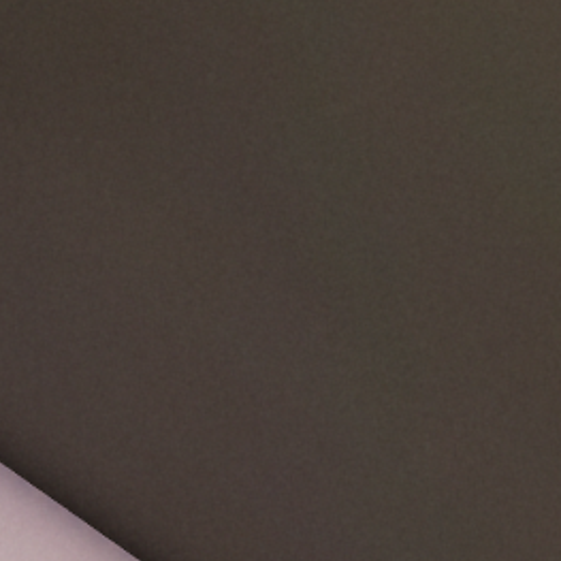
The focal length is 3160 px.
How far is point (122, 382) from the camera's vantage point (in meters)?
0.78

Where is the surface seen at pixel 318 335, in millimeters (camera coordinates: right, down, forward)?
(9, 13, 729)

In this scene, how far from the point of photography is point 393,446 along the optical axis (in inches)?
28.85

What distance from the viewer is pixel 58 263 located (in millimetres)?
772

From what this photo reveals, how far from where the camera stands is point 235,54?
2.297ft

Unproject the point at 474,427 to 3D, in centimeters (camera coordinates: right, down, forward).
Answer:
(4.4, 3.3, 71.3)

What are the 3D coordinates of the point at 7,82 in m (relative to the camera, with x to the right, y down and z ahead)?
(-0.065, -0.047, 0.751)

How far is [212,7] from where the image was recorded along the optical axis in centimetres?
69.7

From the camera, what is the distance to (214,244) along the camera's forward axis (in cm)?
73.5

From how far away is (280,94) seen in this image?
69.8cm

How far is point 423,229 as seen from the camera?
0.69 metres

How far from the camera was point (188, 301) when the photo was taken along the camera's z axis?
0.75 m
